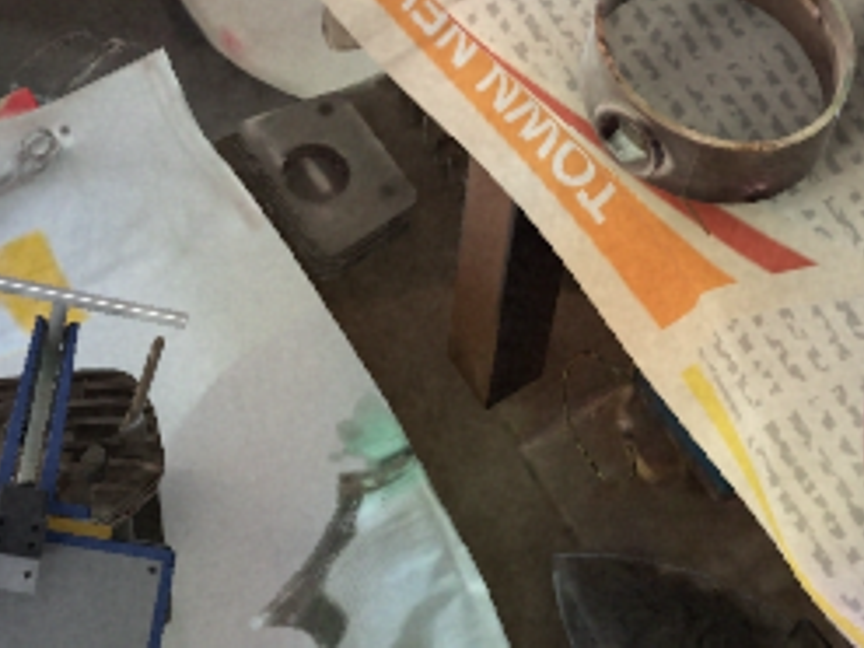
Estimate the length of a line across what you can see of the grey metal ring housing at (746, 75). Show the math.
Actual span: about 12.4 cm
Edge pixels: (591, 24), (842, 108)
Span in the image = sqrt((842 - 591)^2 + (108 - 24)^2) = 265 px
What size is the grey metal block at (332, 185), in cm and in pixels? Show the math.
Actual span: about 12.8 cm
Edge pixels: (278, 108), (379, 251)
Span in the image = sqrt((379 - 278)^2 + (251 - 108)^2) = 175 px
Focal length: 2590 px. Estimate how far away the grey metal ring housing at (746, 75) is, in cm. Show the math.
Distance = focal length * actual span / span in the image = 2590 * 12.4 / 265 = 121.2 cm
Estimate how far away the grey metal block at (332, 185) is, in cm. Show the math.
Distance = focal length * actual span / span in the image = 2590 * 12.8 / 175 = 189.4 cm
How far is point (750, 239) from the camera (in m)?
1.225
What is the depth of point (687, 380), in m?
1.211
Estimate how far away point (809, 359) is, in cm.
119.4
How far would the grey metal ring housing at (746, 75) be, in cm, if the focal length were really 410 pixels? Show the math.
Distance = focal length * actual span / span in the image = 410 * 12.4 / 265 = 19.2 cm
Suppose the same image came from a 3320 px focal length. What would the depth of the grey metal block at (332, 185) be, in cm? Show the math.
Distance = focal length * actual span / span in the image = 3320 * 12.8 / 175 = 242.8 cm
